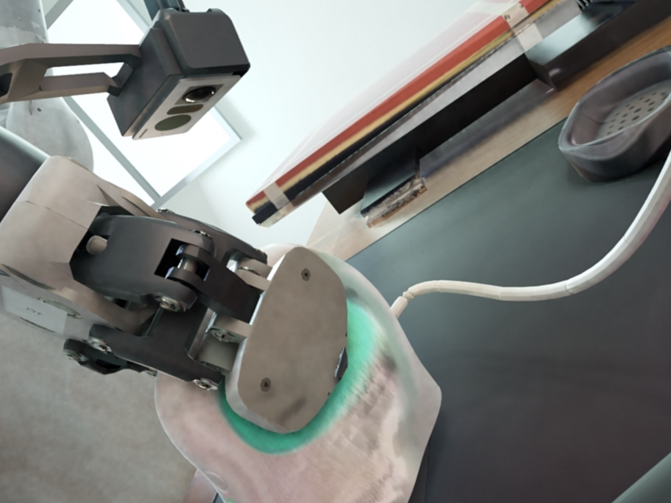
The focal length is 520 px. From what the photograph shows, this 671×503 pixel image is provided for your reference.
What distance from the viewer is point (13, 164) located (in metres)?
0.151

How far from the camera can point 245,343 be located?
0.160 m

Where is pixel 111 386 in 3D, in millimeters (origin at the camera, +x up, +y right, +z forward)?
(-112, -186, 437)

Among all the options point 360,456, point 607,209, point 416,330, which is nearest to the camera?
point 360,456

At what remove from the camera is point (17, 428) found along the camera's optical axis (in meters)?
0.375

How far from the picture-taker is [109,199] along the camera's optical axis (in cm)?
15.6

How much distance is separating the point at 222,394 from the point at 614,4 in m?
0.597

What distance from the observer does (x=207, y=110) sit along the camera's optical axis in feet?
0.795

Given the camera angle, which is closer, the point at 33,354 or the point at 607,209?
the point at 607,209

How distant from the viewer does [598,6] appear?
60.0 cm

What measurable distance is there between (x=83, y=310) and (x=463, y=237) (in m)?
0.314

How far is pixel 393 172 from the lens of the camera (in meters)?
0.659

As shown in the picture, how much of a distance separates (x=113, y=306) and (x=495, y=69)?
446 mm

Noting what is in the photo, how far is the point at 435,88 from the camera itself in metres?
0.512

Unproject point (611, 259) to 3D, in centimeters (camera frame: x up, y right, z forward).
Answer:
(-0.3, 9.1, 17.3)

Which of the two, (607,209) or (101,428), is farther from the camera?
(101,428)

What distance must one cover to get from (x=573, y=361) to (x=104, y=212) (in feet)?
0.642
